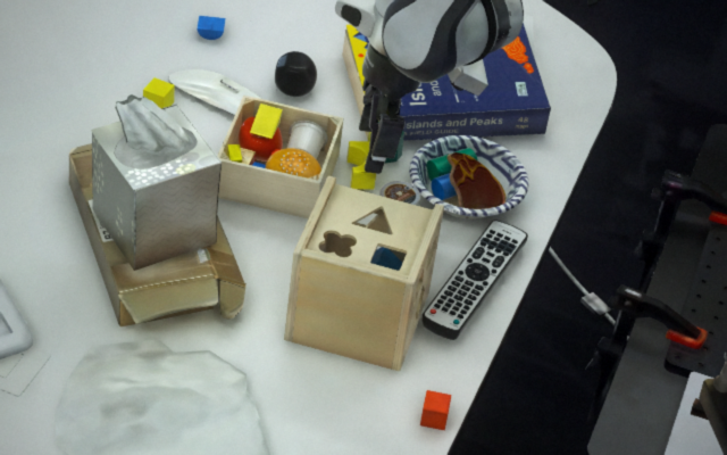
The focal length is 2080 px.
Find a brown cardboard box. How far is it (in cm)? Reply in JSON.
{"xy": [139, 292], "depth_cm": 236.8}
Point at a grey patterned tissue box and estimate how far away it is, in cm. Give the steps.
Position in the image: (165, 154)
Endpoints: (155, 103), (158, 262)
Size in pixels = √((158 − 155)² + (262 − 103)²) = 159 px
Real size ≈ 18.7 cm
Distance = focal length × real size ÷ size in pixels = 2080 × 18.7 ÷ 159 = 244.6 cm
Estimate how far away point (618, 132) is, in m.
3.94
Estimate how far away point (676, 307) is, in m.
2.30
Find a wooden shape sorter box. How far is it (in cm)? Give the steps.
Position in the image: (360, 308)
Endpoints: (339, 355), (381, 195)
Size in pixels = √((381 − 339)² + (355 − 195)²) = 165 px
Real size ≈ 19.0 cm
Distance = focal length × real size ÷ size in pixels = 2080 × 19.0 ÷ 165 = 239.5 cm
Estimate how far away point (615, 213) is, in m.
3.77
